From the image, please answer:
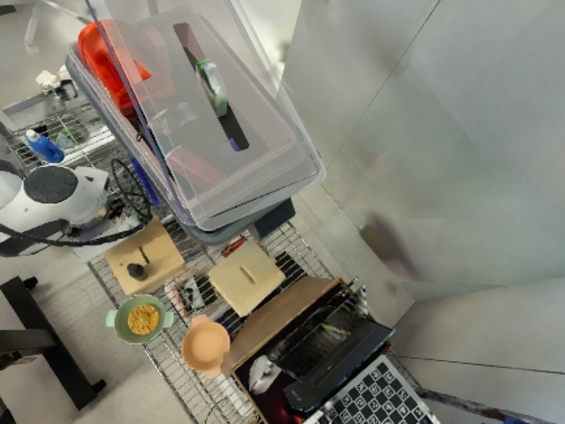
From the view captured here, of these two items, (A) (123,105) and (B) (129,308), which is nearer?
(A) (123,105)

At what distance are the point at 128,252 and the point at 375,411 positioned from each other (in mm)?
670

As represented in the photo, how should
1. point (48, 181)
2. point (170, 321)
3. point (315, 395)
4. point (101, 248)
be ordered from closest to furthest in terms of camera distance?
point (48, 181), point (315, 395), point (101, 248), point (170, 321)

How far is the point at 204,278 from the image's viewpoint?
4.422 ft

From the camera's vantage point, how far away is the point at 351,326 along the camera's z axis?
70.7 centimetres

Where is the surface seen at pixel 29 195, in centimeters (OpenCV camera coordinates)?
(-39.6, -2.7, 53.2)

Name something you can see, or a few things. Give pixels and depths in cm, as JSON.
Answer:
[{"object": "blue detergent bottle", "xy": [46, 151], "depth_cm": 92.1}, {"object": "peach bowl", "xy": [209, 346], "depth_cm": 88.3}, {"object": "plain wooden box", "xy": [248, 269], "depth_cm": 86.8}]

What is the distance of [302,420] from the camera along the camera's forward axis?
696 millimetres

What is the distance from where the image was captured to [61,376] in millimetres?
1350

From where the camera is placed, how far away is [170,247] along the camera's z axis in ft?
2.796

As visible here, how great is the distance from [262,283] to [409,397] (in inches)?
16.58

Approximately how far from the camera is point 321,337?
0.694m

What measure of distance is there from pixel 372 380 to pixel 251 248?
0.433 metres

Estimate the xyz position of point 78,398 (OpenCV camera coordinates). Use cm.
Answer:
(-79.1, 73.1, 133.5)

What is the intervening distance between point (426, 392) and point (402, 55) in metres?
1.037

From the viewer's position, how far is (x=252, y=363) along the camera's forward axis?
0.715 m

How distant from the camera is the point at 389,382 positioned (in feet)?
2.162

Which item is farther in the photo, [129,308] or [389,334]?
[129,308]
